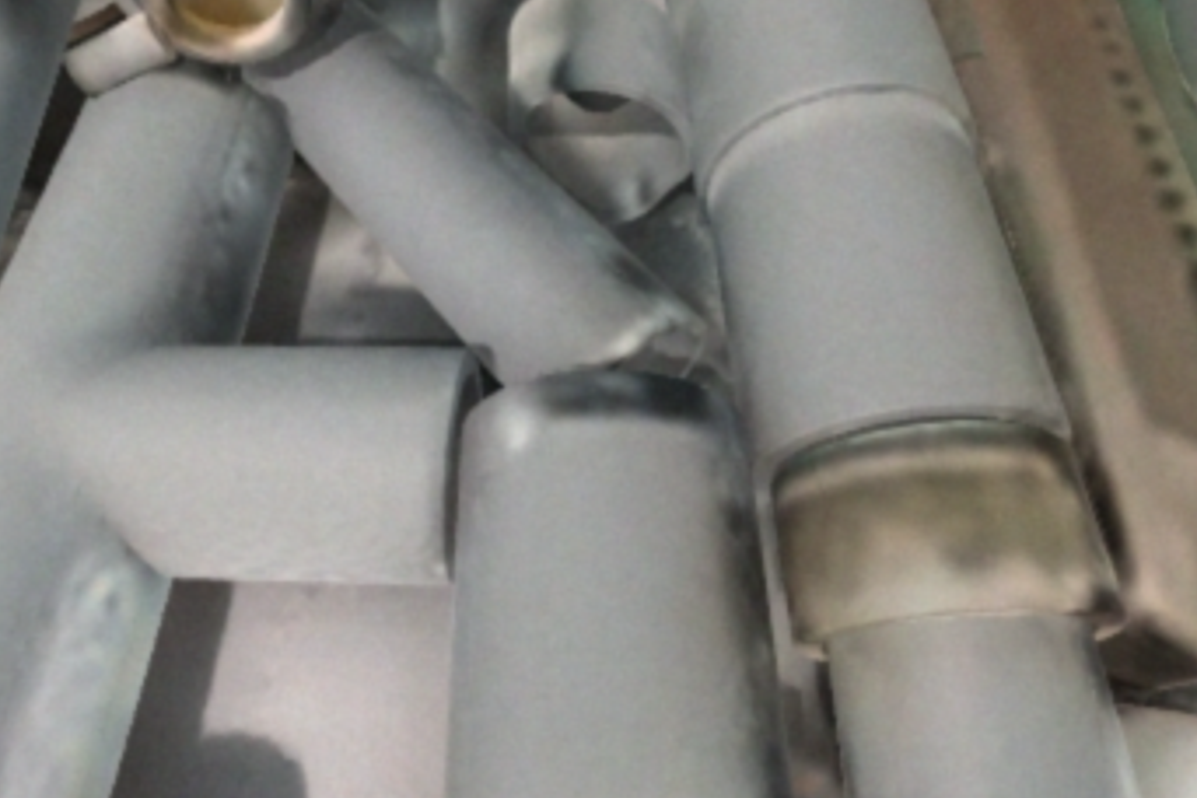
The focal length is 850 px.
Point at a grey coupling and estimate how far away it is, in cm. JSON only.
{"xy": [642, 712], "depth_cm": 5.8}
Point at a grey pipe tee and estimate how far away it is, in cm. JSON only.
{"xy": [113, 348], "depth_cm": 8.1}
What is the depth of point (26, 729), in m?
0.067
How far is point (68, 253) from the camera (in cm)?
8.5
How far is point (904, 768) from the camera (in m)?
0.061
